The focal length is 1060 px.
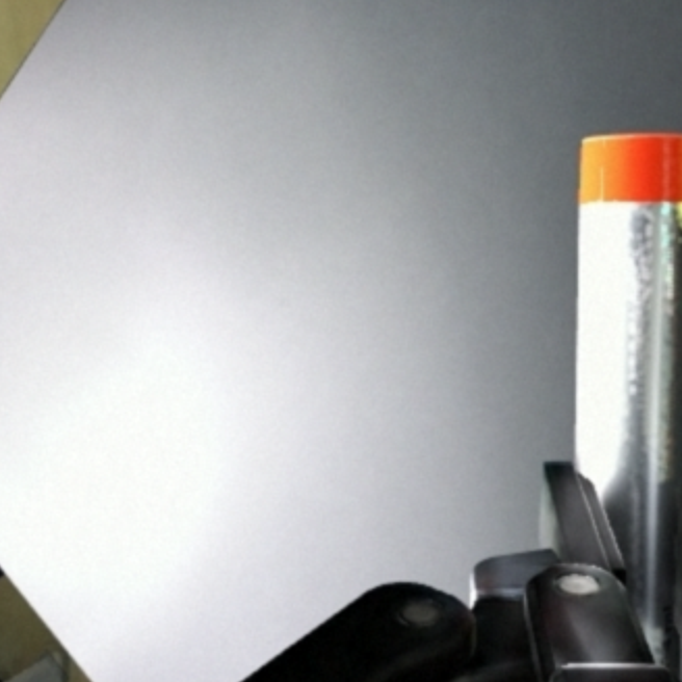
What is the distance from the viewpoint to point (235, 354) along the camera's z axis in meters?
0.358

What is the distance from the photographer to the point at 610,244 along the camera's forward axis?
0.149 meters

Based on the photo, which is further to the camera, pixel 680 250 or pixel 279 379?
pixel 279 379

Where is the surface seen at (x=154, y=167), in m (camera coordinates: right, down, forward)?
(-0.062, -0.058, 0.360)

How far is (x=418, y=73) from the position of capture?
1.027ft

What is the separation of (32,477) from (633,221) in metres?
0.312

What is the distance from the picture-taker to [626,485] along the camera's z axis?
0.495ft

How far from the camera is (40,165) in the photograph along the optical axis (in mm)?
380

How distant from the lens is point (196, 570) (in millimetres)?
380

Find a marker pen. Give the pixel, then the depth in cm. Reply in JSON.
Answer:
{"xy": [658, 196], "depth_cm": 14.6}

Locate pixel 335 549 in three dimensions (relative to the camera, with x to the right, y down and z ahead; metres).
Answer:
(-0.002, 0.070, 0.353)

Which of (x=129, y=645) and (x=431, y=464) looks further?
(x=129, y=645)

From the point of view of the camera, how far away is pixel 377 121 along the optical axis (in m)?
0.321

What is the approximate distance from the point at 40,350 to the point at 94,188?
6.5cm

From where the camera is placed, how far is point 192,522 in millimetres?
378

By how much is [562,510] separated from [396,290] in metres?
0.188

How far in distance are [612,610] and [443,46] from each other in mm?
226

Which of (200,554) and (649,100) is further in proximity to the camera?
(200,554)
